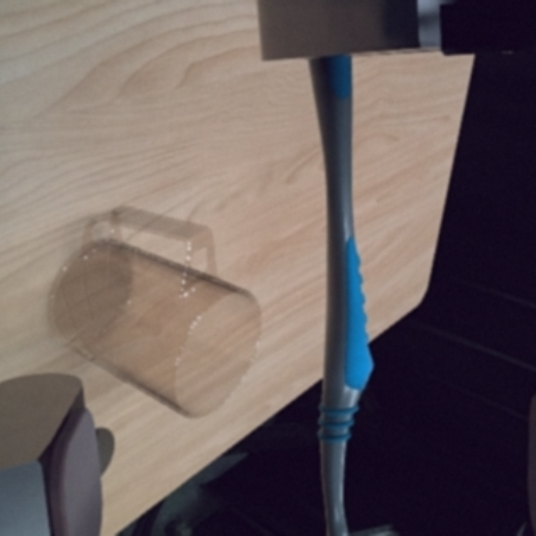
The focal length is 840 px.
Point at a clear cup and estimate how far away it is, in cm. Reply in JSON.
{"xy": [177, 311], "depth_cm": 43.9}
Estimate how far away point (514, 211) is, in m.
1.819
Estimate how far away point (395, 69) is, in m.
0.752
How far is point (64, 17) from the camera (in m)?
0.423
